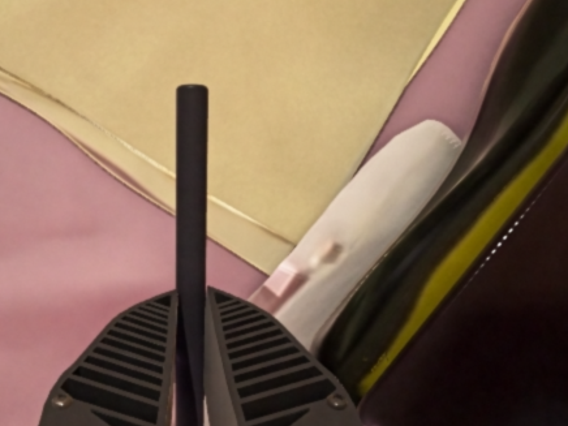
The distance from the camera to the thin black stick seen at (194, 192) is 13.2 centimeters.
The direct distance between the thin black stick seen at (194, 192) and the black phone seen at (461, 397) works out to 15.8 centimeters.
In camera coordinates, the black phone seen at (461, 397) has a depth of 23.1 centimeters.
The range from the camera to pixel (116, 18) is 27.9 centimeters.
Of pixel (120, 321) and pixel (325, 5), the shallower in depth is pixel (120, 321).
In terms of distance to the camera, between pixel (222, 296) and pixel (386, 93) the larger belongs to pixel (386, 93).
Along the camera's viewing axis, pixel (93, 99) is 27.7 centimeters out.
